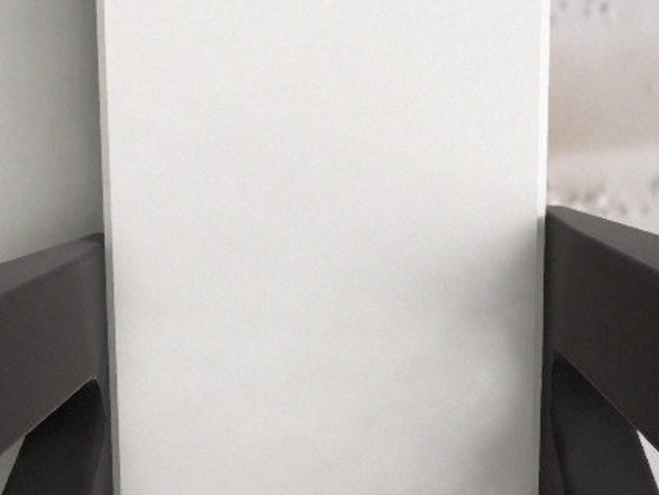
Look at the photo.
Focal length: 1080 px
Question: Estimate depth: the surface at x=380, y=160. (Unit: centimeters)
Answer: 8.5 centimeters.

Question: What distance separates the surface at x=522, y=192 from the surface at x=384, y=416 in centimeters?
Answer: 2.1 centimeters.

Question: Is the surface at x=200, y=195 at less than 20 centimeters from the camera?
Answer: Yes.

Question: distance the surface at x=380, y=160 and the surface at x=35, y=39
(Unit: centimeters)
Answer: 3.5 centimeters.

Question: Based on this photo, what's the distance between the surface at x=347, y=99 and the surface at x=19, y=348 in centimeters?
Answer: 3.2 centimeters.

